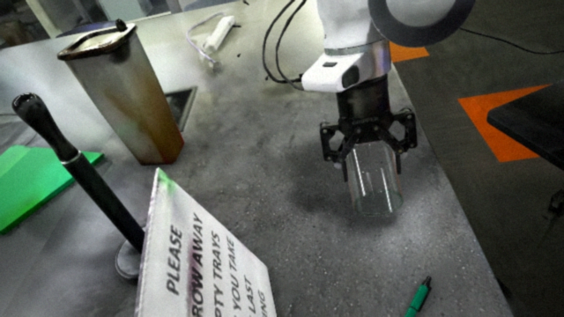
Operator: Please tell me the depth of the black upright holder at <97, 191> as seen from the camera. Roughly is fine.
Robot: 0.50m
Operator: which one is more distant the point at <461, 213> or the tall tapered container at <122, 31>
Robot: the tall tapered container at <122, 31>
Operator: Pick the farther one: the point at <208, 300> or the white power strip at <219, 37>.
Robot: the white power strip at <219, 37>
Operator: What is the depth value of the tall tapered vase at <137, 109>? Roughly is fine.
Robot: 0.70m
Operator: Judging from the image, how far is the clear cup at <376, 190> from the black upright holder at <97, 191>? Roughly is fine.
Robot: 0.40m
